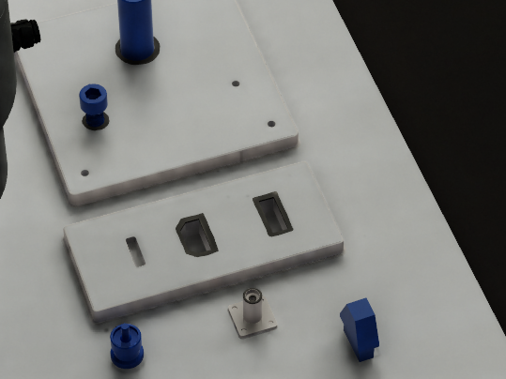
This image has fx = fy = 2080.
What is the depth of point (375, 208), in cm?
94.9
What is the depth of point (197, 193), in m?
0.943
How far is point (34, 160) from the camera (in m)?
0.965
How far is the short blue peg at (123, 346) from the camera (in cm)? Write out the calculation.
Real size ≈ 1.3 cm
Endpoints: (110, 346), (141, 346)
Size in pixels = 141 − 110 = 31 px
Distance = focal length × real size ÷ size in pixels = 2080 × 1.3 ÷ 31 = 87.2 cm
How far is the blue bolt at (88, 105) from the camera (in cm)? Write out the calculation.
Real size ≈ 1.3 cm
Endpoints: (79, 106), (107, 104)
Size in pixels = √((107 − 79)² + (106 − 104)²) = 28 px
Distance = focal length × real size ÷ size in pixels = 2080 × 1.3 ÷ 28 = 96.6 cm
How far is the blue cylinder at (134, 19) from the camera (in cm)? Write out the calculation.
Real size ≈ 1.6 cm
Endpoints: (118, 20), (151, 18)
Size in pixels = √((151 − 118)² + (20 − 18)²) = 33 px
Distance = focal length × real size ÷ size in pixels = 2080 × 1.6 ÷ 33 = 100.8 cm
